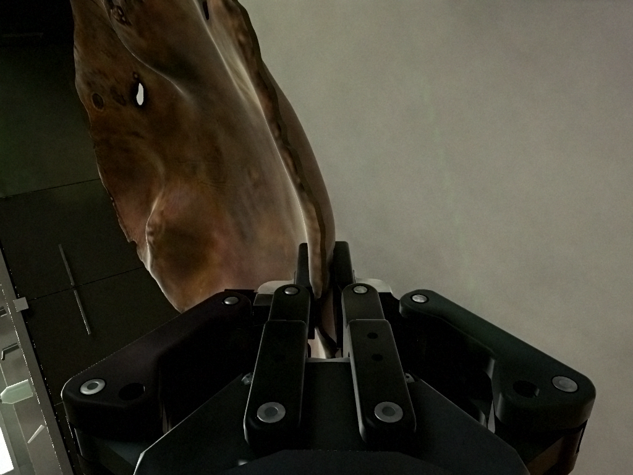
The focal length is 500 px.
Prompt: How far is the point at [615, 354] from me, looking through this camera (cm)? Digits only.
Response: 19.6

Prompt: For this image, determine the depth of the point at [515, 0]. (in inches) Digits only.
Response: 7.5

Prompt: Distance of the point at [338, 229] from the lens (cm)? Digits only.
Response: 32.2

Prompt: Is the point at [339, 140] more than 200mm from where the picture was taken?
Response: yes

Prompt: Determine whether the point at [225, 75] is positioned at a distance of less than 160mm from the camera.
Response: no

